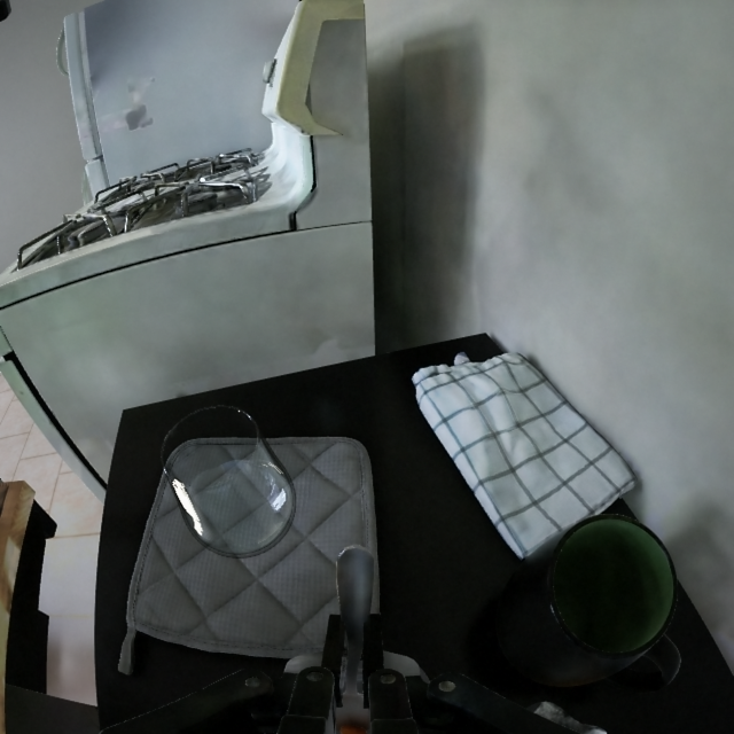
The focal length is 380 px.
> dist point (426, 616) to the checked white towel at (531, 454)? Report lengths in m.
approximately 0.177 meters
> How far apart, point to point, are the mug at (595, 619) and the clear stemless glass at (242, 523)? Report lengths in m.
approximately 0.268 meters
> how far is point (311, 517) from point (237, 693) in real life
Report lengths in m.
approximately 0.219 meters
> What is the Euclidean distance between point (438, 536) and point (322, 653)? Report lengths in m.
approximately 0.202 meters
> Work out how far point (380, 723) is from point (309, 518). Report lengths in m.
approximately 0.235 meters
> Is it point (380, 723) or the checked white towel at (531, 454) that's closer to the camera?
point (380, 723)
> Which of the two, point (309, 518) or the clear stemless glass at (242, 523), is further from the camera?
point (309, 518)
> What's the distance from my viewpoint to the mug at (595, 619)? Report lengths in m.
approximately 0.204 meters
